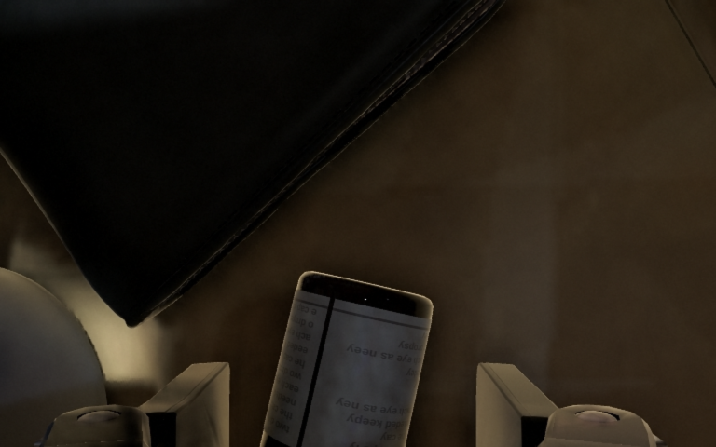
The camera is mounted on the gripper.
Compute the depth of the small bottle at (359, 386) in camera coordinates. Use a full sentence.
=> From the lens, the small bottle at (359, 386) is about 11.1 centimetres away.
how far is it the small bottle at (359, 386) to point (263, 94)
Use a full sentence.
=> A string stretched from the small bottle at (359, 386) to point (263, 94) would measure 5.4 centimetres.
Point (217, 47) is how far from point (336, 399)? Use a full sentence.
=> Point (217, 47) lies at a distance from point (336, 399) of about 6.6 centimetres.
